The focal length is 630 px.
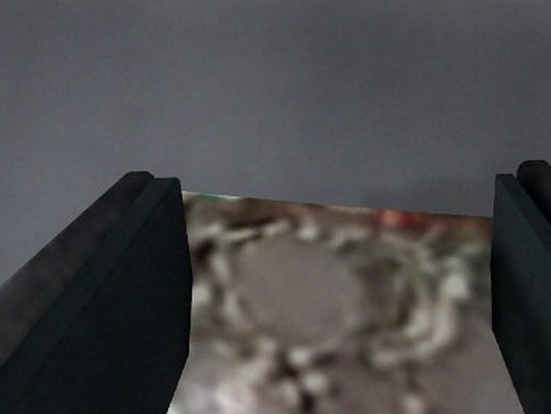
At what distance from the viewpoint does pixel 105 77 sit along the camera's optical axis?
120 millimetres

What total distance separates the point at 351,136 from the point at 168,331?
55mm

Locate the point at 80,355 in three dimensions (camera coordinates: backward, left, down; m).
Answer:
(-0.049, 0.014, 0.011)

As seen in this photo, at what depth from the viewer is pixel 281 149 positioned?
113 mm

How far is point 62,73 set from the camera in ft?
0.399

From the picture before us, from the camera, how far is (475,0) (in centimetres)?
11.5

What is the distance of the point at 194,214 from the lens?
3.38 inches

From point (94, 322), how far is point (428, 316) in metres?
0.042

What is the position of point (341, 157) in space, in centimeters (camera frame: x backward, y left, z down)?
(-11.2, -1.2, -0.9)

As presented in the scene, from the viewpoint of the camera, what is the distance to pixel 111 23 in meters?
0.123

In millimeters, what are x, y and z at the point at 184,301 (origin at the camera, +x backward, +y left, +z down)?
(-78, 11, 11)

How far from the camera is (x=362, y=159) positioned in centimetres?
11.1

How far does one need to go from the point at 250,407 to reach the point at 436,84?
0.066 meters

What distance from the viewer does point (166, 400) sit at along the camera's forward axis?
70mm

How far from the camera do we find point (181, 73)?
0.119 meters
